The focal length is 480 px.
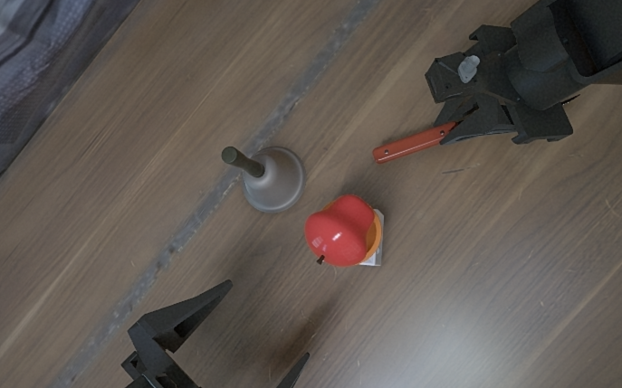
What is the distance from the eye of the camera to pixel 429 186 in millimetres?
500

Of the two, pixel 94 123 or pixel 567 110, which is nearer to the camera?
pixel 567 110

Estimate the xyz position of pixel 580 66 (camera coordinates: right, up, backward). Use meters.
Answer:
(0.188, 0.089, -0.335)

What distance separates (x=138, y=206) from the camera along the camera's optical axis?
584 mm

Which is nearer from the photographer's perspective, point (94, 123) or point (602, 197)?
point (602, 197)

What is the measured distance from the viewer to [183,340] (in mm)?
406

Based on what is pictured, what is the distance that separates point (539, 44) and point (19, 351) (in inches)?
26.18

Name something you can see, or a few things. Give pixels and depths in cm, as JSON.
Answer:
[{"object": "red fruit", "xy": [340, 225], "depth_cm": 38.0}, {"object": "handbell", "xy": [272, 190], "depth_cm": 50.5}, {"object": "fork", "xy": [422, 138], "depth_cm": 47.1}]

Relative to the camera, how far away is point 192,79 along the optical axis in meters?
0.59

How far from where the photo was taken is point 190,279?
0.55 m

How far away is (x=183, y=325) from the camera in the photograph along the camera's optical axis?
40.5 centimetres

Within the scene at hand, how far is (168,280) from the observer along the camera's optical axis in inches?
22.00

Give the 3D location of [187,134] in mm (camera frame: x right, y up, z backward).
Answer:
(-152, 74, -582)

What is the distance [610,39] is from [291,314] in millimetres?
376

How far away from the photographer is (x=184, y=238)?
1.844 ft

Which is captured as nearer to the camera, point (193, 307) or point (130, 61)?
point (193, 307)

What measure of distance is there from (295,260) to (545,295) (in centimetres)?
24.9

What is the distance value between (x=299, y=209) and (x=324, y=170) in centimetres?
5.2
